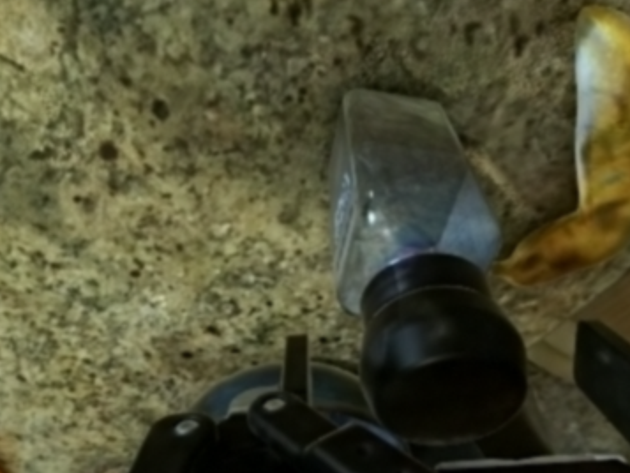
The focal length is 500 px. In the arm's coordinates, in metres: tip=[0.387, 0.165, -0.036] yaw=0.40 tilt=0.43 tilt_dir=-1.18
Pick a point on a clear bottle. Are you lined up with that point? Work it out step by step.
Clear bottle: at (431, 184)
Going straight down, the gripper lands at: (432, 328)
Offset right in the image: about 0.006 m
Offset up in the image: about 0.028 m
Image right, in the arm's axes = (cos(yaw), sin(yaw)) = (cos(0.40), sin(0.40)) = (0.921, 0.389)
Image up, in the arm's axes = (-sin(yaw), cos(yaw)) = (-0.389, 0.921)
Move = offset right * image right + offset up * image up = 0.006 * (0.921, 0.389) + 0.028 * (-0.389, 0.921) = (-0.005, 0.028) m
Goal = tip + move = (0.387, 0.165) + (-0.005, 0.028) = (0.382, 0.193) m
Distance to move = sqrt((-0.005)^2 + 0.028^2) = 0.028 m
Lined up (within 0.02 m)? 0.028 >= 0.02, so no
